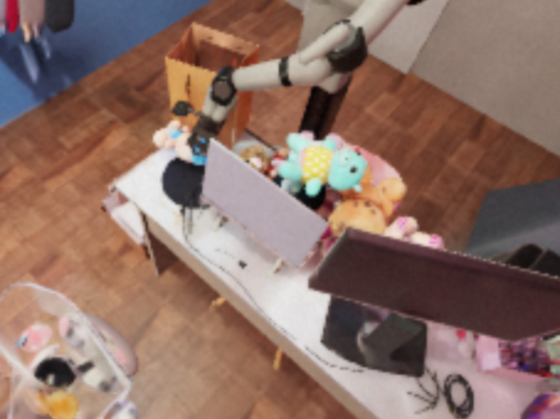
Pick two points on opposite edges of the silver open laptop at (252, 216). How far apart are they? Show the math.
Real size ~ 32.8 cm
Edge pixels: (204, 180), (310, 258)
Apparent size = sqrt((310 - 204)**2 + (258 - 180)**2) = 132 px
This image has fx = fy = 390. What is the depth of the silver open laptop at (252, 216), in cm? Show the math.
Distance = focal length * real size / apparent size = 390 * 32.8 / 132 = 96.9 cm
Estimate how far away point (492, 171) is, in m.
2.285
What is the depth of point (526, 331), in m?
0.787
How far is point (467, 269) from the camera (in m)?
0.622
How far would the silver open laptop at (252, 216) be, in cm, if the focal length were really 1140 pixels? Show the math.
Distance = focal length * real size / apparent size = 1140 * 32.8 / 132 = 283.3 cm
